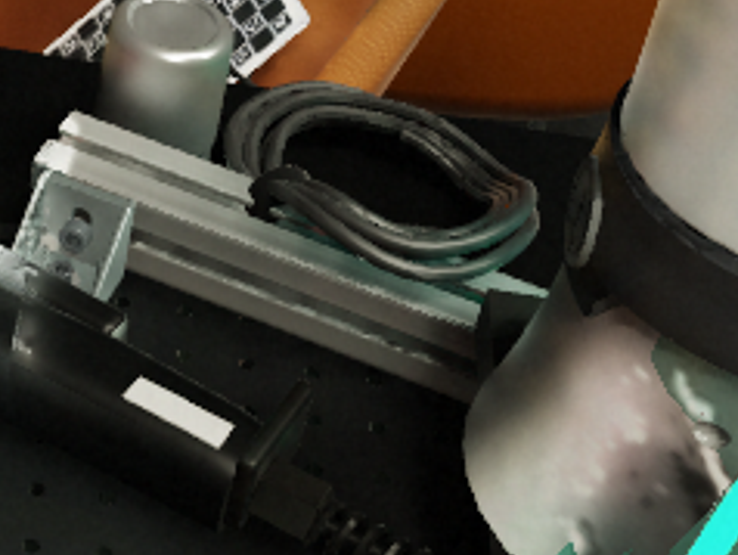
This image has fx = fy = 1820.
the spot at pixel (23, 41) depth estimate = 162.6cm
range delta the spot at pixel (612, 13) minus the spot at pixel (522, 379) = 113.4cm
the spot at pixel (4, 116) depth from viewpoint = 81.7cm
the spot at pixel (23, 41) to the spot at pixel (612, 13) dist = 55.5cm
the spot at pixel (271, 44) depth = 138.5cm
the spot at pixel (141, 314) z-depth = 72.5cm
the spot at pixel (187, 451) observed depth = 63.0cm
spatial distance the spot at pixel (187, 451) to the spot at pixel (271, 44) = 79.1cm
